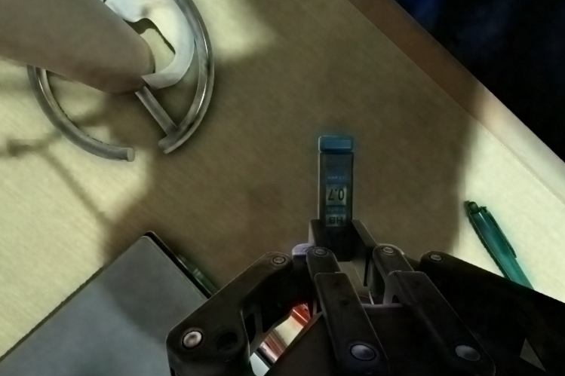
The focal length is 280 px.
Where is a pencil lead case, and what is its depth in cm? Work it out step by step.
Position in the image: (330, 191)
Edge pixels: (318, 198), (352, 199)
Size in pixels = sqrt((352 - 318)^2 + (199 - 198)^2) = 34 px
True size ≈ 2.0 cm
Depth = focal length * true size / size in pixels = 280 * 2.0 / 34 = 16.5 cm
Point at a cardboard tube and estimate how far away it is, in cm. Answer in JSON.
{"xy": [87, 42], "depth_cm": 13.2}
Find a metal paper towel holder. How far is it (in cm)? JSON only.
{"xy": [190, 121], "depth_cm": 19.8}
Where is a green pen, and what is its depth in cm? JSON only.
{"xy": [485, 224], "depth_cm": 20.0}
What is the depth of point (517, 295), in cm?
9.3
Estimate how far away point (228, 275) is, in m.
0.228
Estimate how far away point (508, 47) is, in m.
0.199
